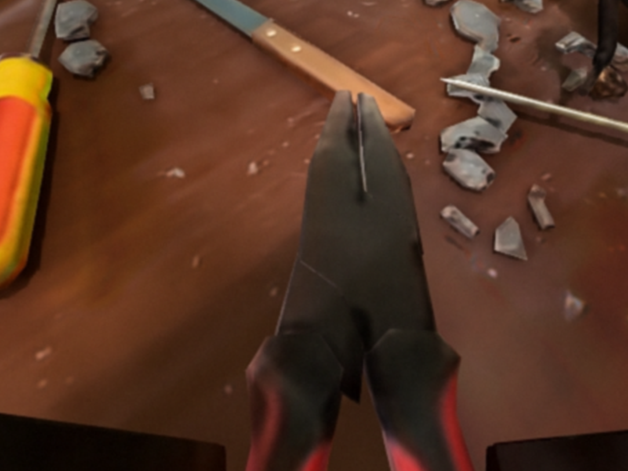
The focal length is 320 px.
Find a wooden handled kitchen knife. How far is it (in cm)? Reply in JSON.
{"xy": [257, 25], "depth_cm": 20.8}
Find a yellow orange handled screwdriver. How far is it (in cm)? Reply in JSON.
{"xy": [20, 169], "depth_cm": 14.5}
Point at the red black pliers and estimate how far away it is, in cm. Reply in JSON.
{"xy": [370, 227], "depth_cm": 7.9}
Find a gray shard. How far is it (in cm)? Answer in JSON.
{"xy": [80, 10], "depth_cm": 20.9}
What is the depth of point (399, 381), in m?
0.063
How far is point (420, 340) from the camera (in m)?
0.066
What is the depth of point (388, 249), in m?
0.077
